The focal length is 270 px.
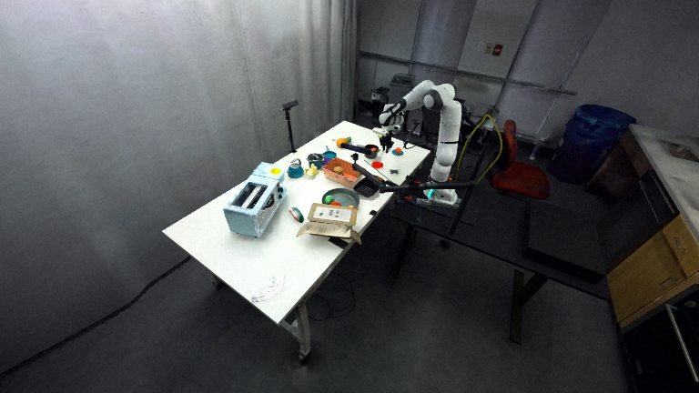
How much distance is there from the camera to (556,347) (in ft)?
6.349

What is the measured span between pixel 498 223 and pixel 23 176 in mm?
2528

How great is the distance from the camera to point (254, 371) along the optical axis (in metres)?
1.732

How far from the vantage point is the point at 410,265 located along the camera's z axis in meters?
2.400

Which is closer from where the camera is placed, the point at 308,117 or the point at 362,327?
the point at 362,327

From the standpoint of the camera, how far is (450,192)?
177.9 cm

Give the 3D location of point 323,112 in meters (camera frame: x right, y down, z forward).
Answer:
(-0.317, -1.028, 3.356)

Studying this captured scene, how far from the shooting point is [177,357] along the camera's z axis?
69.56 inches

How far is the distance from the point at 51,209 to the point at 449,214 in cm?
220.7

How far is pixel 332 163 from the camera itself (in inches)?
80.07

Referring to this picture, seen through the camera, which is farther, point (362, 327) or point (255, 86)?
point (255, 86)

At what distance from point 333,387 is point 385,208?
5.534 feet

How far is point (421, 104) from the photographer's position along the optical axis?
1.631 metres

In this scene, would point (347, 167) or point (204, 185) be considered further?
point (204, 185)

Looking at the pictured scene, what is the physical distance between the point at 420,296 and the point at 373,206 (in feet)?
2.968

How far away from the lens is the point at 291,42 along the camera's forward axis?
248.8cm

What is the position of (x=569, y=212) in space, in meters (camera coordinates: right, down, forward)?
(1.387, 0.101, 1.734)
